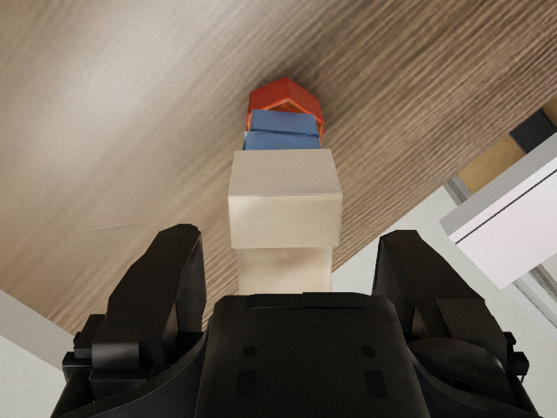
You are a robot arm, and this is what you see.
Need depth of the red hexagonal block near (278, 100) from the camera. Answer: Around 22.8 cm
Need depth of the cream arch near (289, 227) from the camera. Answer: Around 12.5 cm
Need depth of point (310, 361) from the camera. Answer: Around 6.6 cm
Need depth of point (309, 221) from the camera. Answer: Around 12.4 cm
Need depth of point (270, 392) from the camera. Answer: Around 6.1 cm
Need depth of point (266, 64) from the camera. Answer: Around 25.9 cm
